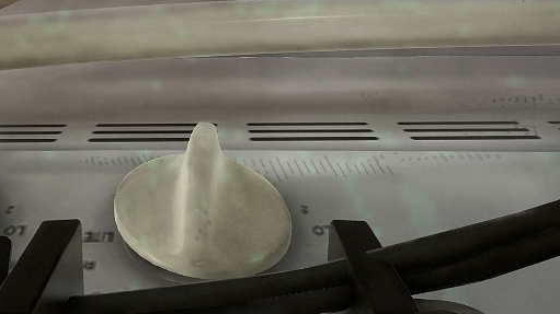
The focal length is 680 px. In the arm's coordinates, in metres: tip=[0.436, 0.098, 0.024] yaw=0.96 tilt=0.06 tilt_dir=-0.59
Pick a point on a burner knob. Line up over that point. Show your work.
Burner knob: at (158, 213)
Where the gripper would land: (204, 175)
Error right in the picture ≈ -0.013 m
Error up in the picture ≈ -0.014 m
Picture right, in the arm's axes = (cos(yaw), sin(yaw)) = (cos(0.96), sin(0.96)) = (0.574, 0.819)
Picture up, in the arm's axes = (-sin(yaw), cos(yaw)) = (-0.819, 0.574)
Move = error right × picture right + error up × picture up = -0.013 × (0.574, 0.819) + (-0.014) × (-0.819, 0.574) = (0.004, -0.019) m
Goal = tip + move = (0.436, 0.098) + (0.004, -0.019) = (0.440, 0.079) m
Length of the move = √(0.004² + (-0.019)²) = 0.019 m
Lined up already (within 0.02 m)? 0.019 < 0.02, so yes
